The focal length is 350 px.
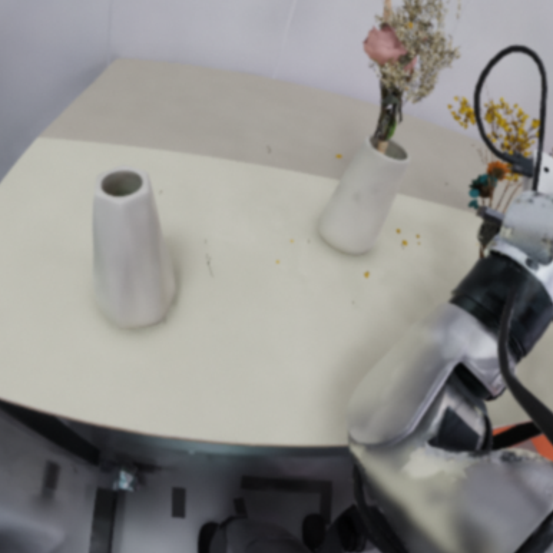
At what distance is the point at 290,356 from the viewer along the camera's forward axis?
335mm

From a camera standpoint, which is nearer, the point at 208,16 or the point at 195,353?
the point at 195,353

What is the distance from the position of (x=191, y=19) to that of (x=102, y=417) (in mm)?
789

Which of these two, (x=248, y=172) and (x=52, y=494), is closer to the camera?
(x=248, y=172)

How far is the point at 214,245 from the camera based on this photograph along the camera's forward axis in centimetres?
39.7

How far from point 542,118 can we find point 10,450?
130.4cm

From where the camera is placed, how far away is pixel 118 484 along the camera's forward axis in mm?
741

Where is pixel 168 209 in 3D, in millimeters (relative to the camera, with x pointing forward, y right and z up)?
(414, -133, 81)

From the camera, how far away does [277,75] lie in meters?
0.75

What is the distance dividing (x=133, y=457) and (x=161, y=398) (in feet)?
2.59

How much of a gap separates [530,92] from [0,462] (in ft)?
6.17

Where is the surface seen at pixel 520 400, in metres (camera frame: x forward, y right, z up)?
(0.085, 0.074, -0.039)

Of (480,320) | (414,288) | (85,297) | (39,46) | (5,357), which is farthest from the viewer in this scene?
(39,46)

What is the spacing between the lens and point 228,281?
0.37 m

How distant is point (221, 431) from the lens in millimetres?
276

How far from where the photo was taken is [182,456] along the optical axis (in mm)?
913

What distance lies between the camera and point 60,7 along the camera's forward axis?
55.3 cm
